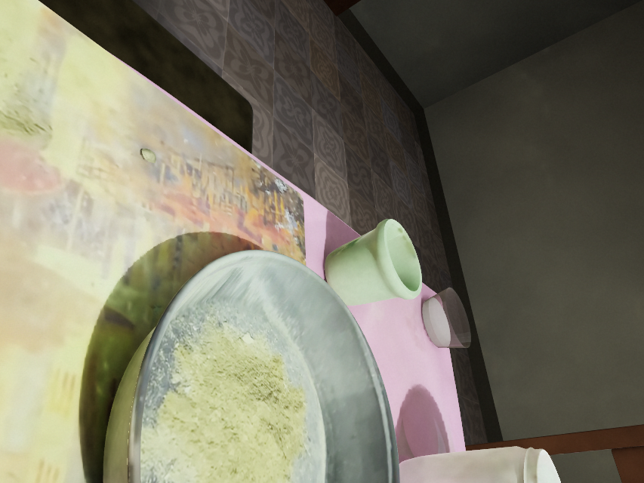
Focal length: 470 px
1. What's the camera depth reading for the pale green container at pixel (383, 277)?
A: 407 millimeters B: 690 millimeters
A
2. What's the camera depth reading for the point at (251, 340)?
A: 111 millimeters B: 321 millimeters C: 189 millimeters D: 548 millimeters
B
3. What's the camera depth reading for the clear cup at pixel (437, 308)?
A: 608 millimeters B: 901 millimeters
A
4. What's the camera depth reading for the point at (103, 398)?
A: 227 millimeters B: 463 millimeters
A
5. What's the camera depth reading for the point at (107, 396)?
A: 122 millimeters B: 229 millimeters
B
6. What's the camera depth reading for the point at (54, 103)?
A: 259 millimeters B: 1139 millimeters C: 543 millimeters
A
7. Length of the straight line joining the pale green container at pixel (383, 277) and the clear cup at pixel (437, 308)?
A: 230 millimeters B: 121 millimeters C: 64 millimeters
A
